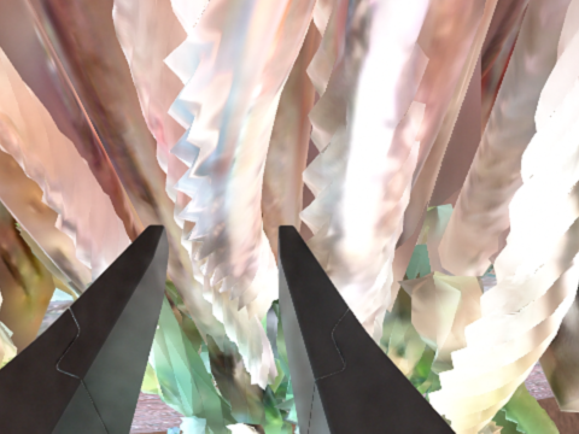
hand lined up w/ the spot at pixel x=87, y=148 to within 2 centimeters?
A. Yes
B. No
B
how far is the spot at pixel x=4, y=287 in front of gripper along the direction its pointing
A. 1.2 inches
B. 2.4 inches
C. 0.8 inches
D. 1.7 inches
D
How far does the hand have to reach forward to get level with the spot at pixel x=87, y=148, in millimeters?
11 millimeters
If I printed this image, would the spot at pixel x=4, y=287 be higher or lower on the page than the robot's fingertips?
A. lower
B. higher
A
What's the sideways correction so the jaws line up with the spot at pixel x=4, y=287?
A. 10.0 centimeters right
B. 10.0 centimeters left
B
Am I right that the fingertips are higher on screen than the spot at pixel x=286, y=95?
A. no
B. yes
A
